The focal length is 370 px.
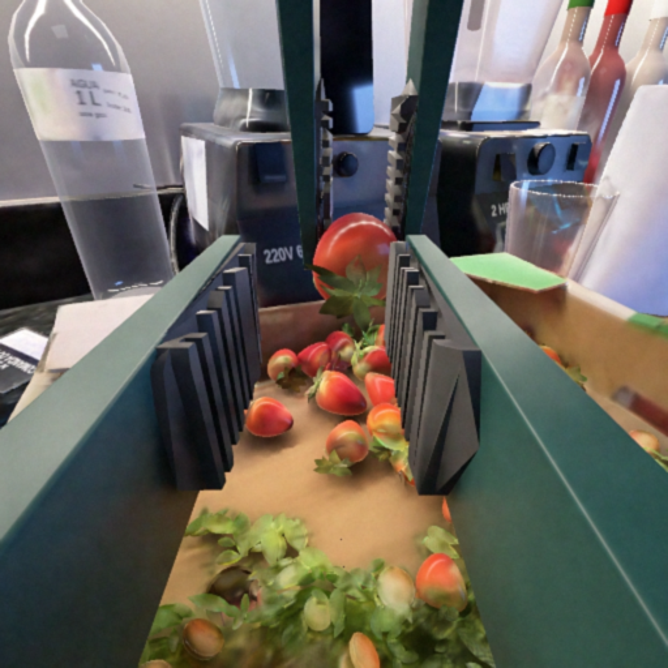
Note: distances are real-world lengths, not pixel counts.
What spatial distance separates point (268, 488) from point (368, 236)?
0.490 ft

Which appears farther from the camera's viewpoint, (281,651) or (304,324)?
(304,324)

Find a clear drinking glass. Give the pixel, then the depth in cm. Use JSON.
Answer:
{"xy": [547, 218], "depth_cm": 28.7}

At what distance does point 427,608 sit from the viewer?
0.145 meters

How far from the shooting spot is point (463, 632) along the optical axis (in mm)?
112

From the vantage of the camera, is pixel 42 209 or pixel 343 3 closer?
pixel 343 3

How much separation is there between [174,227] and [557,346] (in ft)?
1.252

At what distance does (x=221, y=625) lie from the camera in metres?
0.146

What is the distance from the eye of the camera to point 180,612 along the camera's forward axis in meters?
0.139

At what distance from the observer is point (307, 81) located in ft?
0.290

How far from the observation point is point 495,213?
357 mm

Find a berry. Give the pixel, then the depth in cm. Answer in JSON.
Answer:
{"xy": [435, 583], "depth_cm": 14.0}

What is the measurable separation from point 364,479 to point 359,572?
0.163 ft

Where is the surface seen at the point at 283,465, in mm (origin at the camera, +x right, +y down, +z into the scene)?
(-28, 73, 207)

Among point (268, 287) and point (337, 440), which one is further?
point (268, 287)

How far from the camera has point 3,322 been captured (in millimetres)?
365

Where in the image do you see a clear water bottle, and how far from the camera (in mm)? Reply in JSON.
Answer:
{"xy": [61, 110], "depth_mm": 286}

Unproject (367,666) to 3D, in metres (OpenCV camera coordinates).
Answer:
(0.010, 0.101, 0.113)

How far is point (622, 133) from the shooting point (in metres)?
0.284

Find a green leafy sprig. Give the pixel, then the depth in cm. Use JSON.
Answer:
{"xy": [269, 529], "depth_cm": 16.9}

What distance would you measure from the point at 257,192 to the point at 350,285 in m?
0.196
